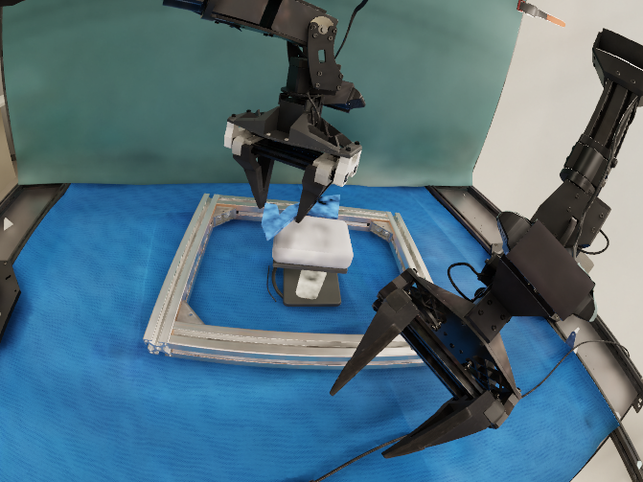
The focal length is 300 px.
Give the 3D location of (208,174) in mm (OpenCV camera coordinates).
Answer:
(-233, -136, 581)

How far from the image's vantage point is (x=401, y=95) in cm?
59.6

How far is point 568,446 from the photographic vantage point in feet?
0.76

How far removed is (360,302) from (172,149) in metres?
0.47

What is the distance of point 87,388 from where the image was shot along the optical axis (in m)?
0.22

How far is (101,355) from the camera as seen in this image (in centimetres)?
25.7

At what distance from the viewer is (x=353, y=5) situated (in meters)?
0.45

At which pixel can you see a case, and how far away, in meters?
(310, 253), 0.329 meters

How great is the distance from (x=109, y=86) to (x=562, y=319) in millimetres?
709

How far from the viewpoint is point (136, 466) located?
7.15 inches

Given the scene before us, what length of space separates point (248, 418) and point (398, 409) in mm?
156

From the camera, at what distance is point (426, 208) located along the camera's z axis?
65.8cm

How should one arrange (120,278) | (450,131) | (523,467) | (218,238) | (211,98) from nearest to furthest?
(523,467), (120,278), (218,238), (211,98), (450,131)

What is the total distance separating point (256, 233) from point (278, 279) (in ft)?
0.35

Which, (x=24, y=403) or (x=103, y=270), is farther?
(x=103, y=270)

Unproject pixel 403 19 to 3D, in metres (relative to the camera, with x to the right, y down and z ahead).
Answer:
(0.170, -0.454, 0.486)

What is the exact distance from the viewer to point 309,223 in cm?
36.4

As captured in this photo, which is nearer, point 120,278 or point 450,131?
point 120,278
